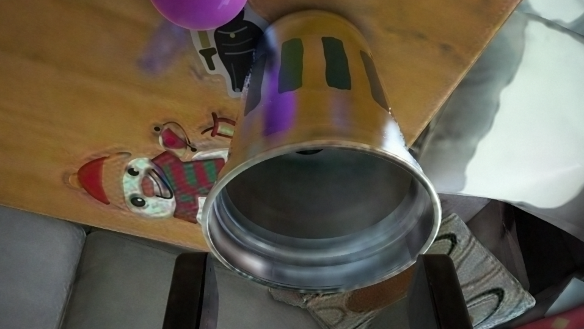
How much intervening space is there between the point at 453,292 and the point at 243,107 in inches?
5.76

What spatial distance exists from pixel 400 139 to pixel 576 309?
4.312 feet

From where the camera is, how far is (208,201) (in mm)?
190

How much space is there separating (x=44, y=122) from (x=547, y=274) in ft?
4.32

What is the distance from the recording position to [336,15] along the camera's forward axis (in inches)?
10.42

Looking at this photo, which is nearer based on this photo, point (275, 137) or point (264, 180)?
point (275, 137)

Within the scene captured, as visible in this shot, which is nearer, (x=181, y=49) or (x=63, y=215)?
(x=181, y=49)

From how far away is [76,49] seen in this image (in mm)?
283

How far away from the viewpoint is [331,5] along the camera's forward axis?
0.871 feet

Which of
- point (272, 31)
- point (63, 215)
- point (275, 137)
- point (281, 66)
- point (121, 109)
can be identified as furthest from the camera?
point (63, 215)

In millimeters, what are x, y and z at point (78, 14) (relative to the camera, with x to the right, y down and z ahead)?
(-115, -81, 269)

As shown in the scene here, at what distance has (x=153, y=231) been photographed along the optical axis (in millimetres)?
402

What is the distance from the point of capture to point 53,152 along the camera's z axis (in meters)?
0.34

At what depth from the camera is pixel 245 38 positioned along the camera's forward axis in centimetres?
27.9

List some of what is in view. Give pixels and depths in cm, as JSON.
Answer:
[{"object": "metal cup", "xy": [311, 93], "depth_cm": 20.2}]

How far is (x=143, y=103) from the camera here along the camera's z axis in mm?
311

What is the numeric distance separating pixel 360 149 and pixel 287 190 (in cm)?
10.2

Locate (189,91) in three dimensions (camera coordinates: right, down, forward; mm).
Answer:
(-62, -45, 305)
